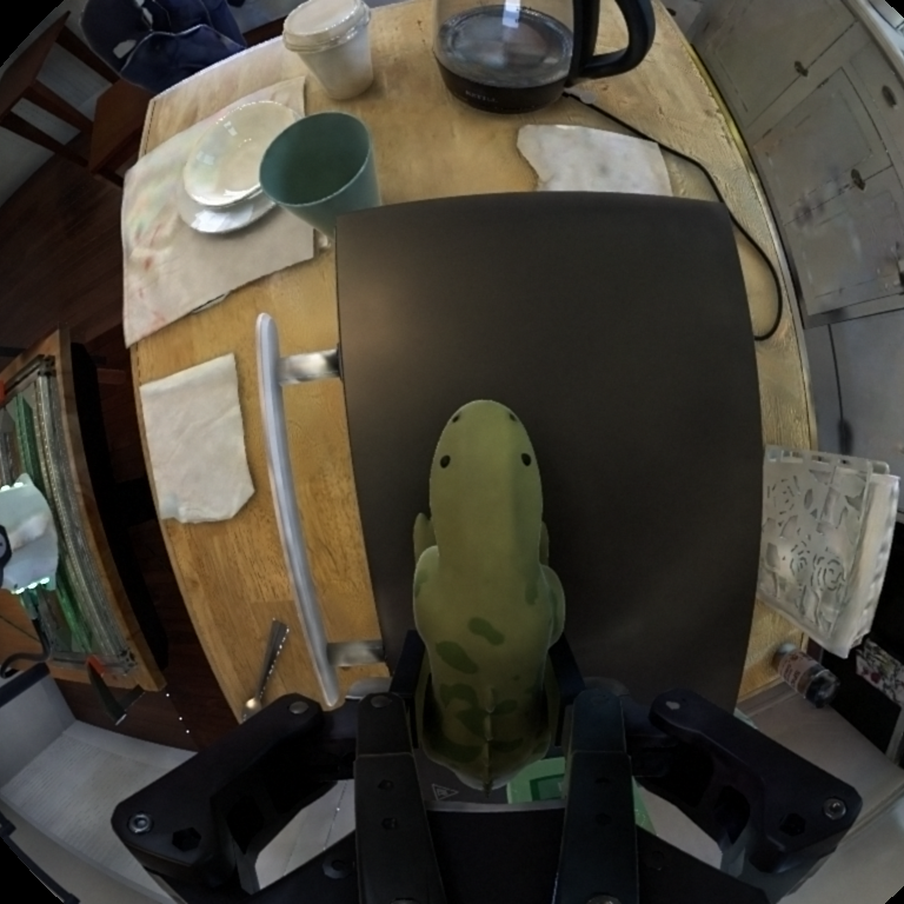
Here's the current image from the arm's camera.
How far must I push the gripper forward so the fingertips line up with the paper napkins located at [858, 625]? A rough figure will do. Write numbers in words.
eight centimetres
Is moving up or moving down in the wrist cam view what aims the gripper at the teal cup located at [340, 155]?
up
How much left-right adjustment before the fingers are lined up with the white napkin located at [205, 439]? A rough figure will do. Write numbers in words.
left by twenty-nine centimetres
